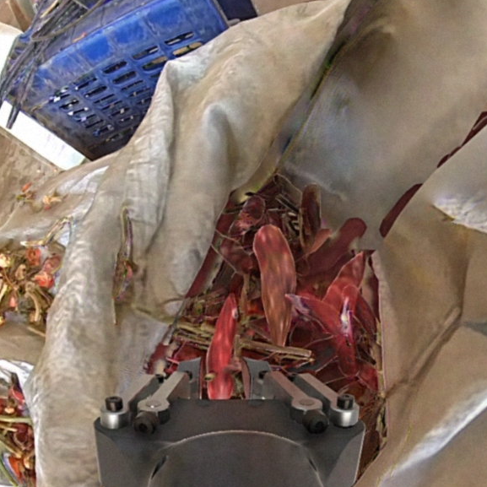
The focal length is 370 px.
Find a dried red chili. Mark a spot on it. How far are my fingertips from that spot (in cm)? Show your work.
Where the fingertips would meet: pixel (221, 360), depth ≈ 23.2 cm
Dried red chili: pixel (273, 283), depth ≈ 22.2 cm
Ahead = object depth - fingertip depth = 22.2 - 23.2 = -1.0 cm
Right of the fingertips ≈ 3.1 cm
Down from the fingertips ≈ -4.9 cm
Total distance = sqrt(ahead^2 + right^2 + down^2) = sqrt((-1.0)^2 + 3.1^2 + (-4.9)^2) = 5.9 cm
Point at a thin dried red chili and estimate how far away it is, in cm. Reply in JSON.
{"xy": [216, 390], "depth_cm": 22.2}
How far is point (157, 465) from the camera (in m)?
0.09
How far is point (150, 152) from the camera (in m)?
0.26
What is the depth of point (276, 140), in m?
0.24
